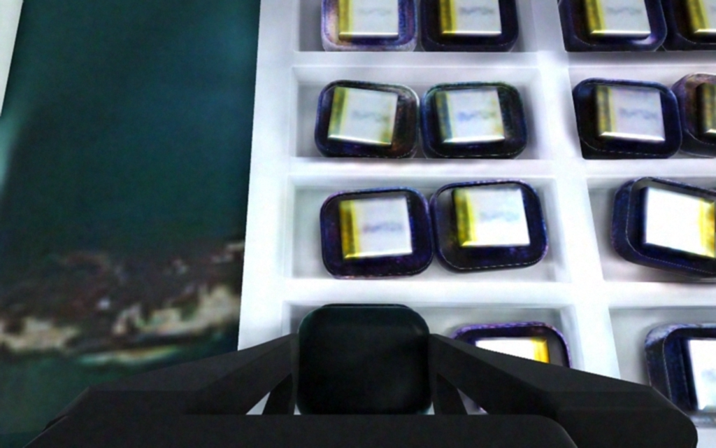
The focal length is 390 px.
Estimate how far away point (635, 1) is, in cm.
18.9
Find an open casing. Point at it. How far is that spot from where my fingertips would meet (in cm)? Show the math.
Where the fingertips would meet: at (363, 351), depth ≈ 13.1 cm
Open casing: at (385, 227), depth ≈ 16.1 cm
Ahead = object depth - fingertip depth = 16.1 - 13.1 = 3.0 cm
Right of the fingertips ≈ 1.0 cm
Down from the fingertips ≈ -4.1 cm
Total distance = √(ahead² + right² + down²) = √(3.0² + 1.0² + (-4.1)²) = 5.2 cm
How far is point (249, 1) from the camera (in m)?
0.22
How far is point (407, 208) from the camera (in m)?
0.17
